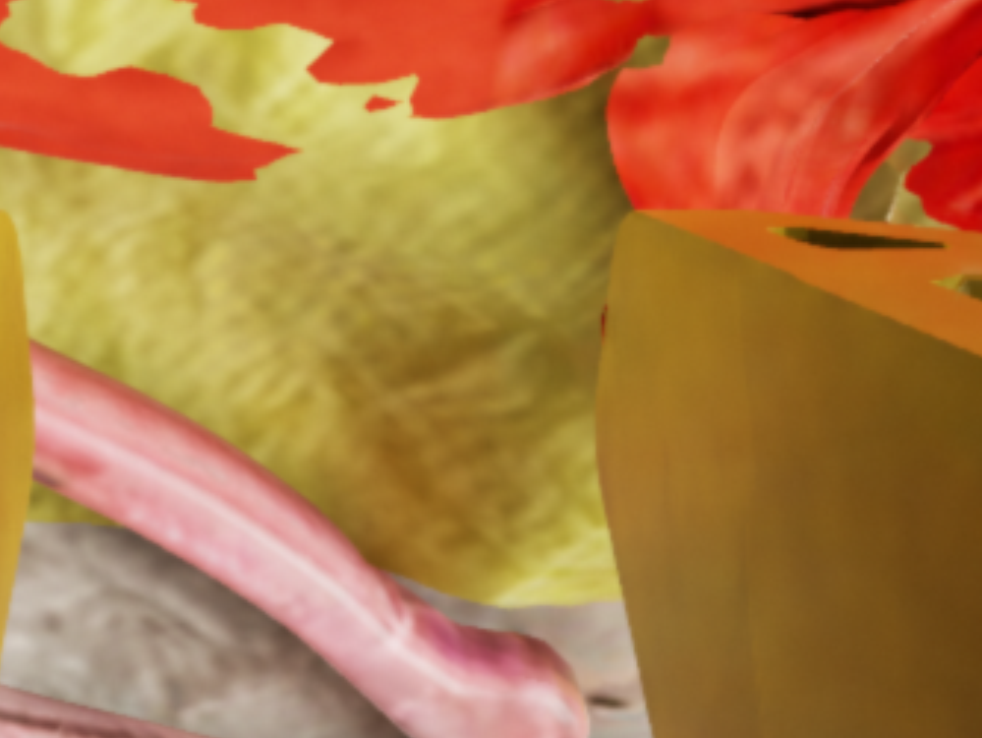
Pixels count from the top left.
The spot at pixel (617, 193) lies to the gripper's right.
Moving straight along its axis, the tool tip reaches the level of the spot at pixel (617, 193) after 6.0cm.
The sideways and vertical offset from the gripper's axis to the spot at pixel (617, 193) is 2.9cm right and 2.4cm down.
